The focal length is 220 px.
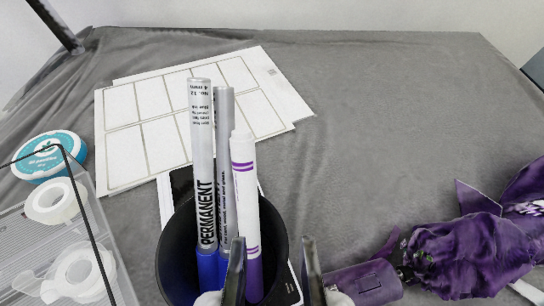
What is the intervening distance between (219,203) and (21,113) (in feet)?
1.408

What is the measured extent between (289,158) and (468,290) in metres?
0.226

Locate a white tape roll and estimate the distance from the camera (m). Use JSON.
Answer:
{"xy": [75, 273], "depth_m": 0.211}

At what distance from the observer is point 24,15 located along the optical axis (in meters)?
0.492

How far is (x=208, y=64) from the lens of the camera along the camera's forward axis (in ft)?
1.416

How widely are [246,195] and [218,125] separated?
46 millimetres

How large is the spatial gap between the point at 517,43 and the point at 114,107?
0.906 m

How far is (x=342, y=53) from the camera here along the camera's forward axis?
1.535ft

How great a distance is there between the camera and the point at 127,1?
18.50 inches

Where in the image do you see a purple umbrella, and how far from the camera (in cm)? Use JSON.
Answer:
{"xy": [490, 249], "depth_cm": 19.9}

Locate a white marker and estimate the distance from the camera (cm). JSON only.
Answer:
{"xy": [251, 211], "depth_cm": 14.5}

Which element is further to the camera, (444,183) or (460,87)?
(460,87)

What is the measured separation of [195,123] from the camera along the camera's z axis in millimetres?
125

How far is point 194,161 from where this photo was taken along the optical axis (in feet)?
0.442

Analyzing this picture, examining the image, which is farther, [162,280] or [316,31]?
[316,31]

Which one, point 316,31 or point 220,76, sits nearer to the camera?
point 220,76

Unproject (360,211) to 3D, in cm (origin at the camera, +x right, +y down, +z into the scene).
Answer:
(11.1, 7.3, 27.8)

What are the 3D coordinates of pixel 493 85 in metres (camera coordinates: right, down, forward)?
(0.416, -0.127, 0.419)

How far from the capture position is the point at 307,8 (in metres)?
0.483

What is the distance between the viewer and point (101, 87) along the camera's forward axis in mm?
397
